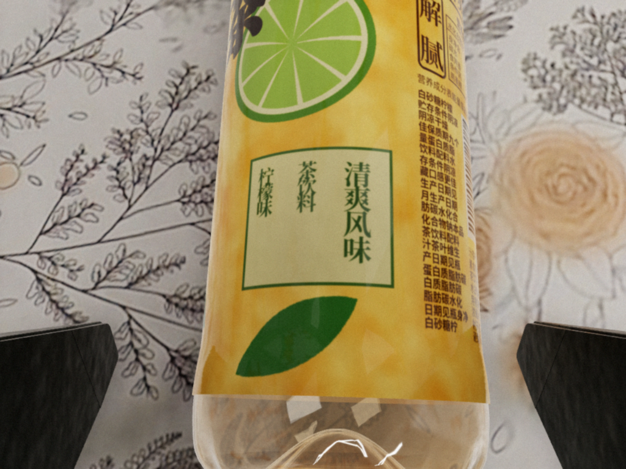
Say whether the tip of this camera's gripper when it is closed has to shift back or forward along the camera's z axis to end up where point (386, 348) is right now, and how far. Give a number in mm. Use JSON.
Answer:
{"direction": "back", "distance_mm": 30}

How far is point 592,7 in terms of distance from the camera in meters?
0.192

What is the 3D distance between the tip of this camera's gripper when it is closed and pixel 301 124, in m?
0.042

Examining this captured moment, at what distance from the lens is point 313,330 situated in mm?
97

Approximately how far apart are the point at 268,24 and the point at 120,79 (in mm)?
82

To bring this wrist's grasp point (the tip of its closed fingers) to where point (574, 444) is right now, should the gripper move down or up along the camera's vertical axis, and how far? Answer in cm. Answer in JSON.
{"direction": "down", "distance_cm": 2.2}

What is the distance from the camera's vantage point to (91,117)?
18.0 cm

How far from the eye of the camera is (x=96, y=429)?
0.496 feet

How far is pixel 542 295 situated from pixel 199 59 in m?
0.131

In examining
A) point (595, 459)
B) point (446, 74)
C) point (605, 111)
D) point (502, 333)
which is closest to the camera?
point (595, 459)

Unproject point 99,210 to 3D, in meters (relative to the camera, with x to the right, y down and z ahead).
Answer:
(-0.065, -0.007, 0.170)

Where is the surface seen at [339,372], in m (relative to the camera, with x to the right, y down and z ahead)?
(0.004, 0.023, 0.094)

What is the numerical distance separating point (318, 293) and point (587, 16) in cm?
15.6

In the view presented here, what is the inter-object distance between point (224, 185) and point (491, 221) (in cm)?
8.8

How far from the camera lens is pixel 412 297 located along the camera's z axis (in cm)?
10.0

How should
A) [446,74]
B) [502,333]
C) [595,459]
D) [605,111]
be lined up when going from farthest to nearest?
1. [605,111]
2. [502,333]
3. [446,74]
4. [595,459]

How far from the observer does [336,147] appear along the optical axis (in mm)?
107

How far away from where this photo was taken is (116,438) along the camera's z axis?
150mm

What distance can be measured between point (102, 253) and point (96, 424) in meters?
0.048

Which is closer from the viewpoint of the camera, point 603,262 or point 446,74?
point 446,74

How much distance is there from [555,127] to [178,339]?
133mm

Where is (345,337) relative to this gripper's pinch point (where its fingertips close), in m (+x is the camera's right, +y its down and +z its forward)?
(0.005, 0.000, -0.030)

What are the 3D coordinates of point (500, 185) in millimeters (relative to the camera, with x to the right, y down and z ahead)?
(58, -15, 172)

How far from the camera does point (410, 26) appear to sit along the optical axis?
0.118 m

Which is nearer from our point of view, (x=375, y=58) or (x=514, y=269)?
(x=375, y=58)

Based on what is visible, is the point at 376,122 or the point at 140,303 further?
the point at 140,303

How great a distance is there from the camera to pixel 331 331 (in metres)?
0.096
